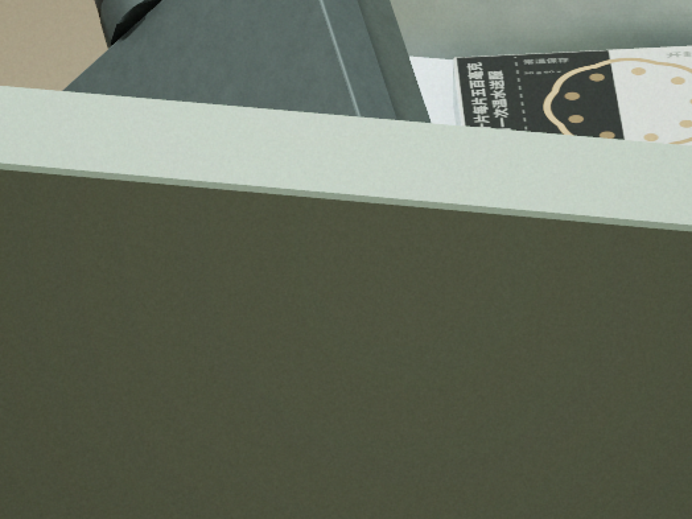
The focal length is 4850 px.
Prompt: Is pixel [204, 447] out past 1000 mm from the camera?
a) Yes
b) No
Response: b

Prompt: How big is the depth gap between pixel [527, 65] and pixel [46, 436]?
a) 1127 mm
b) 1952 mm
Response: a

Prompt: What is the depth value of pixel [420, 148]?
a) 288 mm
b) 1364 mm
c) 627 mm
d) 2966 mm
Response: c

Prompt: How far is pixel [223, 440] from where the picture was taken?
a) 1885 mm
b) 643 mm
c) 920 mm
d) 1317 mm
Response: b

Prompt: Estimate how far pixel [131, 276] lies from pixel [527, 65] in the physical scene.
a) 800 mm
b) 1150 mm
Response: b

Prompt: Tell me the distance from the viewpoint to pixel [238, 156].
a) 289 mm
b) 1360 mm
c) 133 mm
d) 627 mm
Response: d

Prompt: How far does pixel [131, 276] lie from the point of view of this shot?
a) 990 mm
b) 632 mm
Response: b

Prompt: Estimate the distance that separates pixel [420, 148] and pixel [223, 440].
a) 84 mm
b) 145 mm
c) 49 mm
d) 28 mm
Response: c

